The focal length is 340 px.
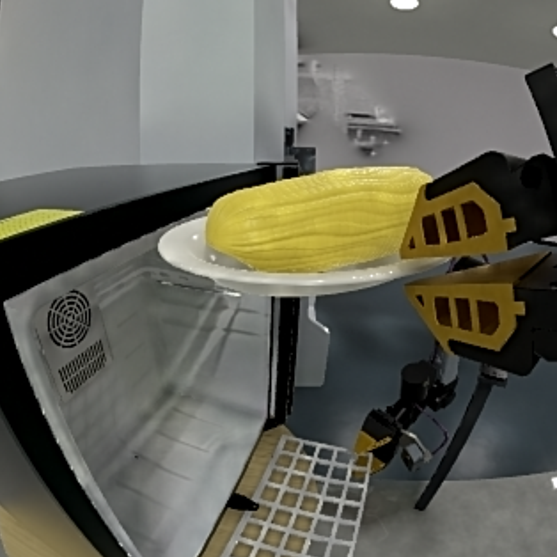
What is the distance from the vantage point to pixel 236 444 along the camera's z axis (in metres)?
0.522

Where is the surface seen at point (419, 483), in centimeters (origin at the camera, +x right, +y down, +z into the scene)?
(59.7, 86.2, 117.3)

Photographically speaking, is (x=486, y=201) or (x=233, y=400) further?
(x=233, y=400)

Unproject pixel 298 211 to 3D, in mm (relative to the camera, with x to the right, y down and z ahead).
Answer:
(8, -27, 137)

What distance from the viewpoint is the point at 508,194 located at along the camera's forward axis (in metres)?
0.073

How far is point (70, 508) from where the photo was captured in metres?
0.138

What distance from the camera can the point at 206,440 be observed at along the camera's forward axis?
520 mm

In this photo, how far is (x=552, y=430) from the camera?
4.245 ft

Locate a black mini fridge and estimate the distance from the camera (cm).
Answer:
[66, 297], 36.8 cm

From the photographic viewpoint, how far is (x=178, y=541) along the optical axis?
34.3cm

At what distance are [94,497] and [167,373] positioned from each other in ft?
1.519

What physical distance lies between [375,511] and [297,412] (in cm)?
65.3

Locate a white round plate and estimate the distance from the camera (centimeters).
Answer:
(171,247), 14.2 centimeters

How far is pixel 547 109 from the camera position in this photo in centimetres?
5.4

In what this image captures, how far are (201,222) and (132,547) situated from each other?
25.9 centimetres

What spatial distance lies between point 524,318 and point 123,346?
0.527m

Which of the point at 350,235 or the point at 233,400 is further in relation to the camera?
the point at 233,400

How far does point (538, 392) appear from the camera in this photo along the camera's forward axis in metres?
1.583

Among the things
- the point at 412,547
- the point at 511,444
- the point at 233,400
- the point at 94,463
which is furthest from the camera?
the point at 511,444
